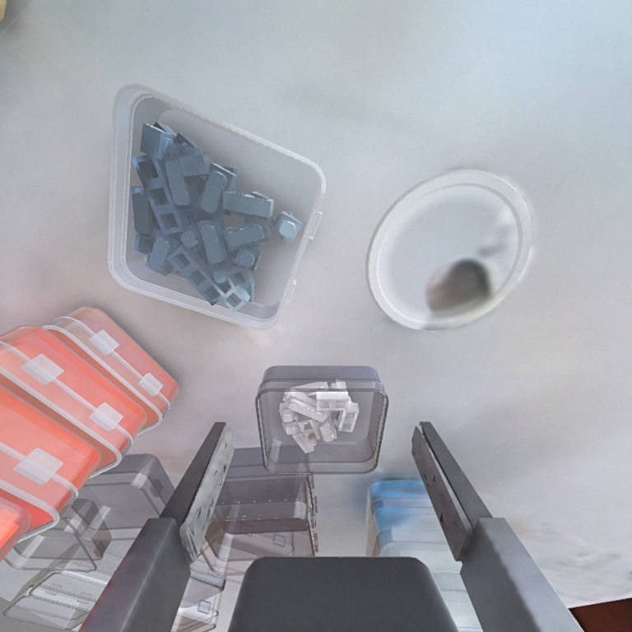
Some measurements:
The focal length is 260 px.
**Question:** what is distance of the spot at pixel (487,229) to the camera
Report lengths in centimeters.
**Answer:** 9.3cm from the camera.

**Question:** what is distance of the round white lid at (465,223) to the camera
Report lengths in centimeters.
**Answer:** 9.2cm from the camera.

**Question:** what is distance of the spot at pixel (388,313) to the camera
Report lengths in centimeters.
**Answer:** 10.7cm from the camera.

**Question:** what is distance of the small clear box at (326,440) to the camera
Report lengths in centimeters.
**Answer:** 11.7cm from the camera.

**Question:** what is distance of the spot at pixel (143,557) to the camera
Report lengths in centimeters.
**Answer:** 6.1cm from the camera.

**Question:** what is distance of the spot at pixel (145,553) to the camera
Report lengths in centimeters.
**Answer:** 6.2cm from the camera.

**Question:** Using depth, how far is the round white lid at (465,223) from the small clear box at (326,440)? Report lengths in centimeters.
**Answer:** It's about 10.4cm.

